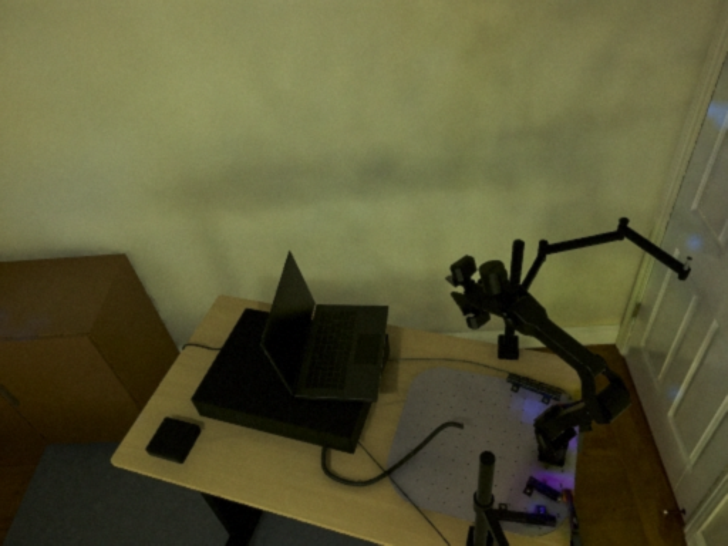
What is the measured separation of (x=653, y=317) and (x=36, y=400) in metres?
2.63

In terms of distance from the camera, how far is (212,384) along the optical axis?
1649 millimetres

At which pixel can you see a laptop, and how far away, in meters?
(339,340), 1.694 meters

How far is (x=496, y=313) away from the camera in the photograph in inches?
51.40

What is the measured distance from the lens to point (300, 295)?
5.560 ft

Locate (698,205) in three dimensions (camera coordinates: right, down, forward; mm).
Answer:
(1142, -230, 1964)

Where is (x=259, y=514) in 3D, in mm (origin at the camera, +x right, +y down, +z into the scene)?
(-423, 976, 2332)

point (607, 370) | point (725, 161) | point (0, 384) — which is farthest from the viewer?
point (0, 384)

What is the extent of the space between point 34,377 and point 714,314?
2.54 m

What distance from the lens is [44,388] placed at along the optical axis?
238.7 centimetres

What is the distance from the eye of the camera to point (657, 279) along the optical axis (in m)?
2.32

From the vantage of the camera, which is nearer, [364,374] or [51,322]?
[364,374]

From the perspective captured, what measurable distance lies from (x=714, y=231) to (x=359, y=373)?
1244 millimetres

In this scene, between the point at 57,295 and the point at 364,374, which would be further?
the point at 57,295

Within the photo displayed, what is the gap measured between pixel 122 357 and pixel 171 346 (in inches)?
18.45

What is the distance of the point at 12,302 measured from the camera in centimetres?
230.9

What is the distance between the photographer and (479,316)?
1419 millimetres

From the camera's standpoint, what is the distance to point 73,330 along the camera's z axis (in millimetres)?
2161
